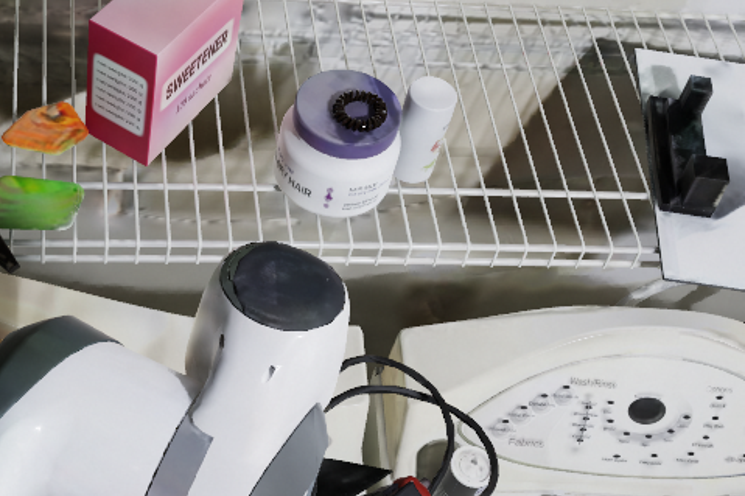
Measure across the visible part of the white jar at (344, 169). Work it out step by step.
True size ≈ 9.9 cm
Edges: (275, 152), (390, 180)
Size in the image = √((390 − 275)² + (180 − 152)²) = 118 px
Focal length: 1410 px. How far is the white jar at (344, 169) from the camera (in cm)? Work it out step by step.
Distance from the camera = focal length × true size / size in the image = 1410 × 9.9 / 118 = 118.3 cm
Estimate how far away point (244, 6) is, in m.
1.38
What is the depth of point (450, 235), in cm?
169.1
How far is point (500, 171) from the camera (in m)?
1.61
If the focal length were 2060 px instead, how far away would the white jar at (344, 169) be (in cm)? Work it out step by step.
Distance from the camera = focal length × true size / size in the image = 2060 × 9.9 / 118 = 172.8 cm
